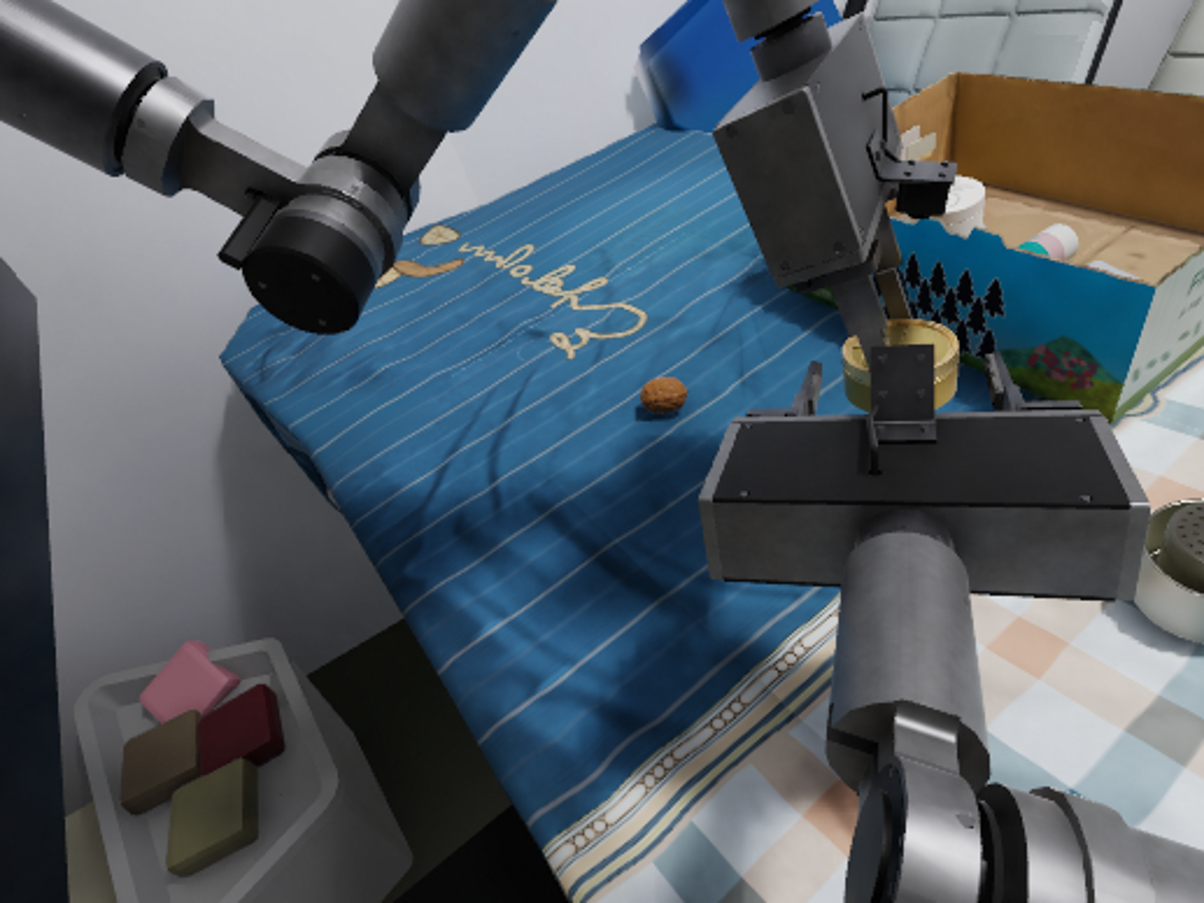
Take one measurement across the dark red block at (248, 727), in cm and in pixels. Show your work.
True size ≈ 12.1 cm
Opposite edges: (198, 735), (281, 722)
Apparent size = √((281 - 198)² + (735 - 722)²) = 84 px
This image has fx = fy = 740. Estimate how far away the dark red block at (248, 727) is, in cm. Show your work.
Distance = focal length × true size / apparent size = 740 × 12.1 / 84 = 106.6 cm
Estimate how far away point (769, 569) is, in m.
0.313
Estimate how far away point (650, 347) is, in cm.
74.4
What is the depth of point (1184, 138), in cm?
61.9
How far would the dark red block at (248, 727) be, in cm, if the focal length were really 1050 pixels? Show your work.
Distance = focal length × true size / apparent size = 1050 × 12.1 / 84 = 151.2 cm
